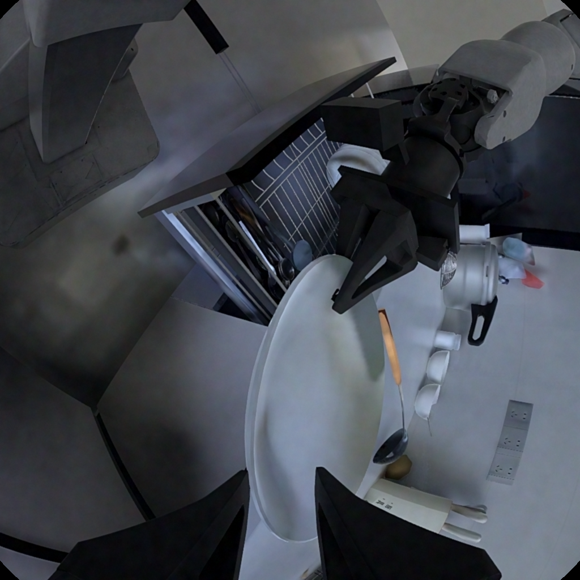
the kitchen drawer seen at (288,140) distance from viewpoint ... 293 millimetres
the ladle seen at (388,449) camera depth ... 529 millimetres
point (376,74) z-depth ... 471 millimetres
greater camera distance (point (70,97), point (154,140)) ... point (154,140)
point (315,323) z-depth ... 197 millimetres
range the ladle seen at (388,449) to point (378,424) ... 401 millimetres
